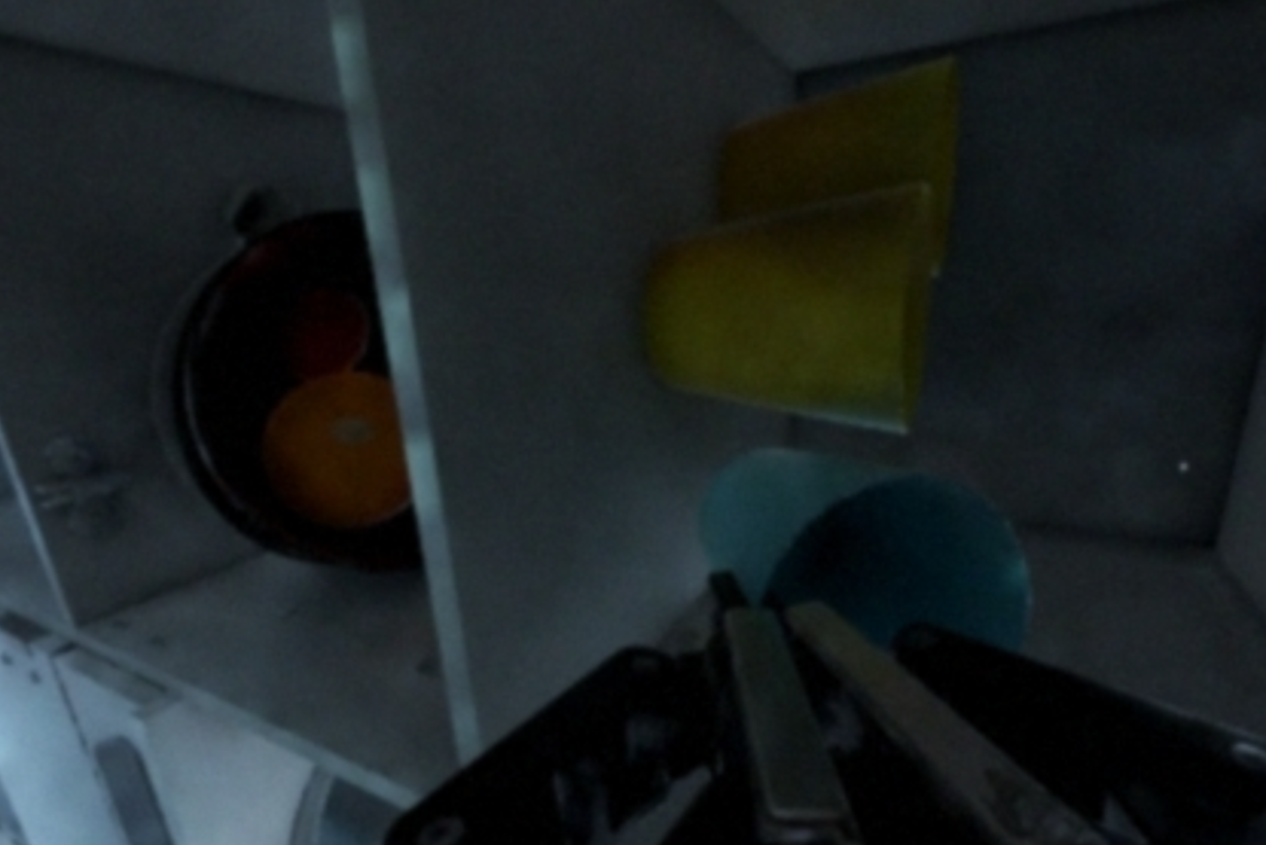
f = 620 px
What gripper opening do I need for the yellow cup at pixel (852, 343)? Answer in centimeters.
6.2cm
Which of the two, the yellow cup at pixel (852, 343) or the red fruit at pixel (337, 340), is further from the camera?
The red fruit
